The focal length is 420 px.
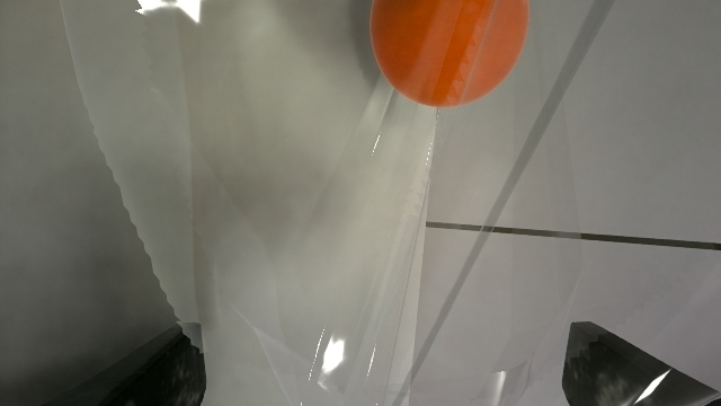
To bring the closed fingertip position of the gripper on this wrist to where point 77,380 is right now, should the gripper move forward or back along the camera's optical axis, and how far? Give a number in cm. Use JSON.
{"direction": "back", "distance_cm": 1.9}

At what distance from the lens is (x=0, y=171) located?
3.26 inches

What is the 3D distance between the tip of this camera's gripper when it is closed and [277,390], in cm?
7.8

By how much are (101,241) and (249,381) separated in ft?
0.27

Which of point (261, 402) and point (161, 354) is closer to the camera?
point (161, 354)

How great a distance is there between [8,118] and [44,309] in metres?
0.04

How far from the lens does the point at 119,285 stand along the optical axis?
107 mm

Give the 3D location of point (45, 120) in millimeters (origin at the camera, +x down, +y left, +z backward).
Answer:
(-18, 67, -90)

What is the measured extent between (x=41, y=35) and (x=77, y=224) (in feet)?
0.14

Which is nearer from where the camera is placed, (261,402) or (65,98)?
(65,98)

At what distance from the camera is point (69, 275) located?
96mm

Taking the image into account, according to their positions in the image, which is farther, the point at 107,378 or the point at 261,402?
the point at 261,402

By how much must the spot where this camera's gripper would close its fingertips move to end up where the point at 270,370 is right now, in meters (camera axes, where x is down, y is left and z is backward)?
(0.026, 0.043, -0.051)

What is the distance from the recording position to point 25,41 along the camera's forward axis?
8.5 centimetres

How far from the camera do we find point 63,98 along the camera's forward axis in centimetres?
9.3

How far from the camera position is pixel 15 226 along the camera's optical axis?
0.09 metres

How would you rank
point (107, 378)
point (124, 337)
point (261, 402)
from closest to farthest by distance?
point (107, 378) → point (124, 337) → point (261, 402)

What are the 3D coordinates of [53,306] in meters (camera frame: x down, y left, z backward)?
(0.023, 0.068, -0.093)

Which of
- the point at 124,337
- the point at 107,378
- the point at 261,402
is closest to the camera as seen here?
the point at 107,378

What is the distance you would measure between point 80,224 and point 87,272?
0.01 meters

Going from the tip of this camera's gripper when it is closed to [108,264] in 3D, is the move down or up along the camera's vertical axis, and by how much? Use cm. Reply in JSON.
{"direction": "up", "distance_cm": 2.5}

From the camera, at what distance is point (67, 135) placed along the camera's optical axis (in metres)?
0.09

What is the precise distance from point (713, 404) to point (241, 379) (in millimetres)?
134

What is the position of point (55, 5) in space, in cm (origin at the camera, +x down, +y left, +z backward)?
(-4.3, 6.6, -9.0)

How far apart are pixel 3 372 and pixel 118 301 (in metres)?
0.03

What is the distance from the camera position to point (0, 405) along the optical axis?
0.09m

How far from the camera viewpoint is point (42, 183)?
0.294ft
